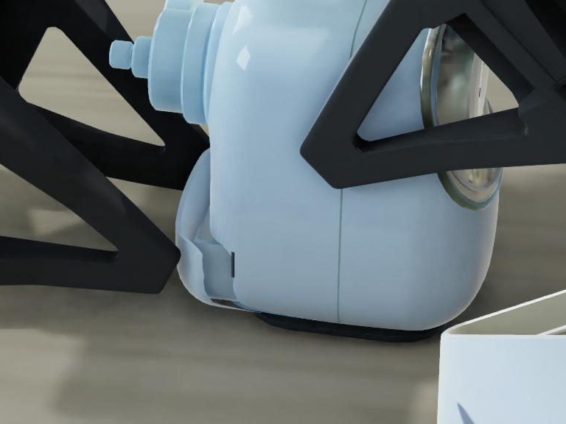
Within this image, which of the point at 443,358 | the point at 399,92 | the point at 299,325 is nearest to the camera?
the point at 443,358

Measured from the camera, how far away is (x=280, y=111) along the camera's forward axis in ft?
2.27

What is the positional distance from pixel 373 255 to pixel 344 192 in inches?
0.78

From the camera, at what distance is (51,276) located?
2.381ft

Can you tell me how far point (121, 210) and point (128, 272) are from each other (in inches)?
0.78

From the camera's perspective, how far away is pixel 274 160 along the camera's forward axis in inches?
27.52

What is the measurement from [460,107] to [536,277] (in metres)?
0.08

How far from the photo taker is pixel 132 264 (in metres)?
0.72

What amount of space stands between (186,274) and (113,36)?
0.07m

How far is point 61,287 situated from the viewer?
2.456 feet

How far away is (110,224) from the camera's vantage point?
715 mm

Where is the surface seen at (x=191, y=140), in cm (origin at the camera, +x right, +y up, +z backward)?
(-2.5, 2.0, -76.5)

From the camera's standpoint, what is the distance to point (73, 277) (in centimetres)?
72.6

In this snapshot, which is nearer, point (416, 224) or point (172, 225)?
point (416, 224)

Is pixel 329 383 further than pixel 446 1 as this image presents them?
Yes

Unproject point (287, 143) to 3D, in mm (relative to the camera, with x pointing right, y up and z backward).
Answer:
(1, 17, -696)

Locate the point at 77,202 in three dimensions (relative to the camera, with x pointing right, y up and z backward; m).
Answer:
(-0.053, 0.002, -0.711)

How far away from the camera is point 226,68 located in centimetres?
69.7

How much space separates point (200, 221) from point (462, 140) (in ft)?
0.30

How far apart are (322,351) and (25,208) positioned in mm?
108

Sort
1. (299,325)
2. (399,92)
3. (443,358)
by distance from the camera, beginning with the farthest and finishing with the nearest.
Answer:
(299,325)
(399,92)
(443,358)

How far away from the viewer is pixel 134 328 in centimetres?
73.3

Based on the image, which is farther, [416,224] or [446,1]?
[416,224]
